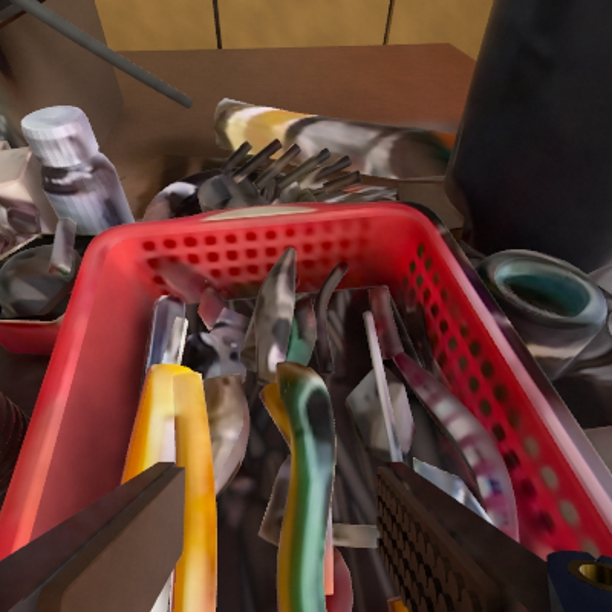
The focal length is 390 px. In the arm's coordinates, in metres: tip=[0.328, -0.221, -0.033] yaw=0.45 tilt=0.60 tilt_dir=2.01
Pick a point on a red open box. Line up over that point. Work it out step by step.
Red open box: at (31, 334)
Going straight down, the gripper lands at: (280, 542)
Error right in the picture ≈ -0.154 m
Error up in the picture ≈ 0.119 m
Picture right, in the arm's axes = (cos(yaw), sin(yaw)) = (cos(0.45), sin(0.45)) = (0.900, 0.435)
Picture up, in the arm's axes = (-sin(yaw), cos(yaw)) = (-0.435, 0.900)
Move = error right × picture right + error up × picture up = -0.154 × (0.900, 0.435) + 0.119 × (-0.435, 0.900) = (-0.190, 0.040) m
Goal = tip + move = (0.328, -0.221) + (-0.190, 0.040) = (0.138, -0.181) m
Length of the move = √((-0.190)² + 0.040²) = 0.194 m
Lined up already (within 0.02 m)? 0.194 ≥ 0.02, so no
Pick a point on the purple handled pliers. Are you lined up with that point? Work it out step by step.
Purple handled pliers: at (496, 490)
Going straight down, the gripper lands at: (280, 542)
Error right in the picture ≈ 0.090 m
Error up in the picture ≈ 0.024 m
Picture right, in the arm's axes = (cos(yaw), sin(yaw)) = (cos(0.45), sin(0.45)) = (0.900, 0.435)
Picture up, in the arm's axes = (-sin(yaw), cos(yaw)) = (-0.435, 0.900)
Move = error right × picture right + error up × picture up = 0.090 × (0.900, 0.435) + 0.024 × (-0.435, 0.900) = (0.071, 0.061) m
Goal = tip + move = (0.328, -0.221) + (0.071, 0.061) = (0.399, -0.160) m
Length of the move = √(0.071² + 0.061²) = 0.094 m
Lined up (within 0.02 m)? 0.094 ≥ 0.02, so no
